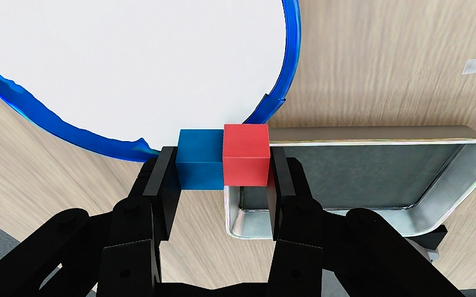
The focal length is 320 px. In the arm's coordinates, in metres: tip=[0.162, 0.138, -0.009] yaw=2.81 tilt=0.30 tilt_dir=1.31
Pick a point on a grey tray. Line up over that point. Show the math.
Grey tray: at (444, 203)
Going straight down, the gripper lands at: (223, 142)
Gap right in the picture ~ 0.184 m
Gap up in the picture ~ -0.120 m
Picture right, in the arm's axes = (cos(yaw), sin(yaw)) = (cos(2.81), sin(2.81)) = (-0.946, 0.326)
Picture up, in the arm's axes = (-sin(yaw), cos(yaw)) = (-0.326, -0.946)
Move = gap right * picture right + gap up * picture up = 0.184 * (-0.946, 0.326) + (-0.120) * (-0.326, -0.946) = (-0.135, 0.174) m
Target = tip + move = (0.162, 0.138) + (-0.135, 0.174) = (0.027, 0.312) m
Length of the move = sqrt((-0.135)**2 + 0.174**2) = 0.220 m
Lined up to begin with (within 0.02 m)? 0.220 >= 0.02, so no
